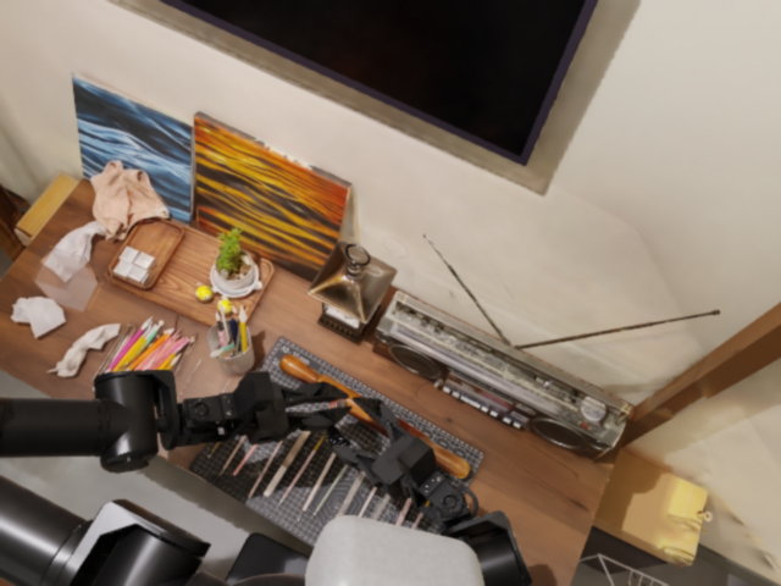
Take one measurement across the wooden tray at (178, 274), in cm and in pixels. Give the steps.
True size: about 17.7 cm
Opposite edges: (159, 305), (193, 228)
Size in pixels = sqrt((193 - 159)^2 + (305 - 228)^2) = 84 px
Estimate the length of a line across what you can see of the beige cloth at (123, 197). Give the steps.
True size: about 12.5 cm
Opposite edges: (107, 163), (135, 222)
Size in pixels = sqrt((135 - 107)^2 + (222 - 163)^2) = 65 px
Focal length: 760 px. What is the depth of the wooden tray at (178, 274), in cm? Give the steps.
Distance = focal length * true size / size in pixels = 760 * 17.7 / 84 = 160.1 cm
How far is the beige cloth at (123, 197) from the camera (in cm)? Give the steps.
Distance = focal length * true size / size in pixels = 760 * 12.5 / 65 = 146.2 cm
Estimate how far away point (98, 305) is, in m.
1.477
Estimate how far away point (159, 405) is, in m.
1.098
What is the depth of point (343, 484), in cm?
137.4
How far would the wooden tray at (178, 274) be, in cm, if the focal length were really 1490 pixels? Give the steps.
Distance = focal length * true size / size in pixels = 1490 * 17.7 / 84 = 314.0 cm
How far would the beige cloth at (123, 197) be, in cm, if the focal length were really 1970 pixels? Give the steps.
Distance = focal length * true size / size in pixels = 1970 * 12.5 / 65 = 378.8 cm
